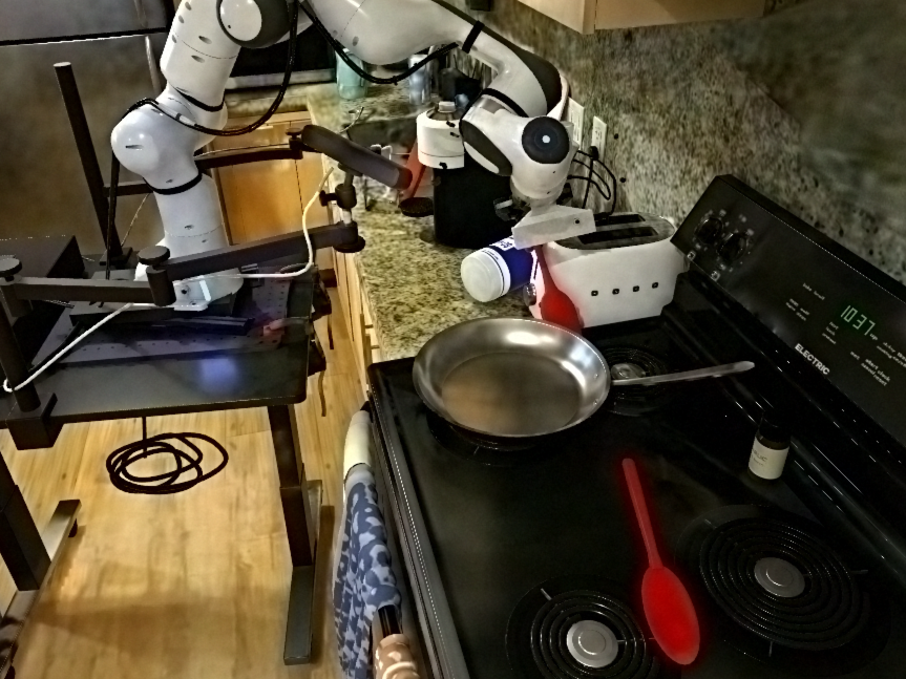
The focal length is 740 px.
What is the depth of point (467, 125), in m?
1.109
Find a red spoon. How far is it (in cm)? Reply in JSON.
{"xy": [660, 607], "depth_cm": 86.4}
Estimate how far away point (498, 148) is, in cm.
109.6
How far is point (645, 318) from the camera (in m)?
1.386
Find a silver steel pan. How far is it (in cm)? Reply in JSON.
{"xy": [568, 382], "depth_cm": 122.3}
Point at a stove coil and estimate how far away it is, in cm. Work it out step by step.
Position in the image: (781, 574)
Edge pixels: (706, 588), (857, 584)
Apparent size = √((857 - 706)² + (588 - 584)²) = 151 px
Physical size ≈ 17.8 cm
Depth = focal length × physical size / apparent size = 740 × 17.8 / 151 = 87.2 cm
